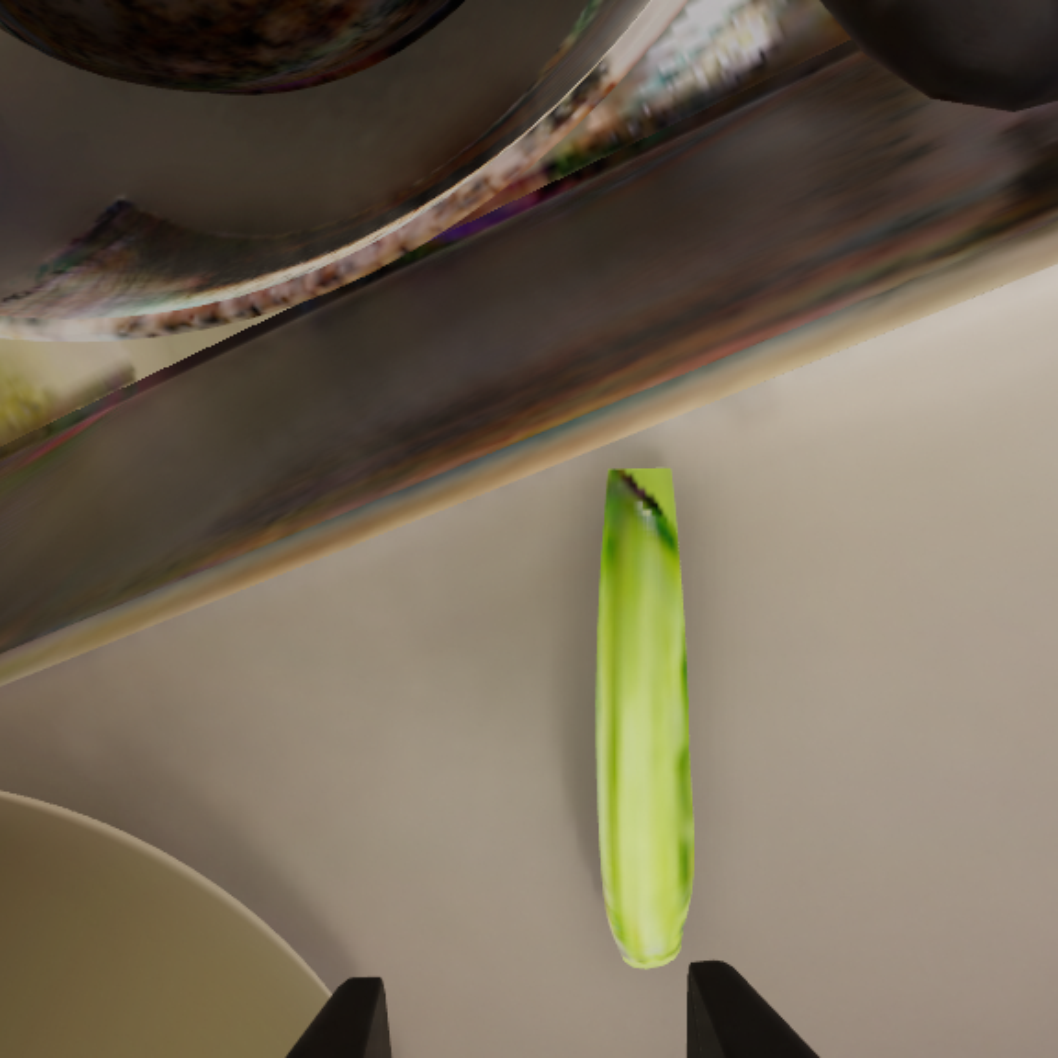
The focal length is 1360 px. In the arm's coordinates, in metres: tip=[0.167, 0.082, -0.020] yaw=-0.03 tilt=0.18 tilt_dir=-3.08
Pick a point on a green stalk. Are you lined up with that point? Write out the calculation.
Green stalk: pixel (647, 869)
Where the gripper would land: (601, 678)
Gap right in the image ~ 0.006 m
Gap up in the image ~ -0.014 m
Image right, in the arm's axes = (cos(yaw), sin(yaw)) = (cos(-0.03), sin(-0.03)) = (1.000, -0.030)
Image up, in the arm's axes = (-sin(yaw), cos(yaw)) = (0.030, 1.000)
Move = gap right * image right + gap up * image up = 0.006 * (1.000, -0.030) + (-0.014) * (0.030, 1.000) = (0.006, -0.014) m
Goal = tip + move = (0.167, 0.082) + (0.006, -0.014) = (0.173, 0.068) m
Distance to move = sqrt(0.006**2 + (-0.014)**2) = 0.015 m
Lined up (within 0.02 m)? 0.015 < 0.02, so yes
